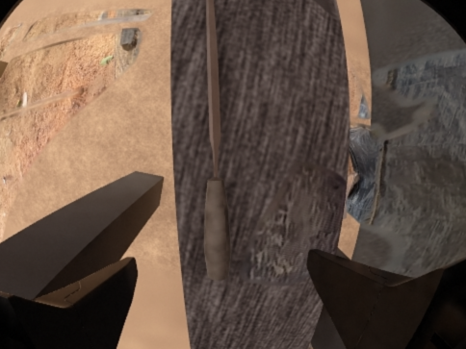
What planar nudge makes the fingers point straight at the spot at x=215, y=120? I need it in centimetres.
0.1 left, 7.4 up
how much sideways and how much vertical for the gripper to target the spot at x=34, y=273
I need it in centimetres.
24.7 left, 9.8 down
Teleop check — nudging the hand 20 cm forward, would it still be short of the spot at x=215, y=120? (Y/N)
N
What's the approach distance from the fingertips to the spot at x=34, y=273? I need it in centimetres. Digits only.
11.8
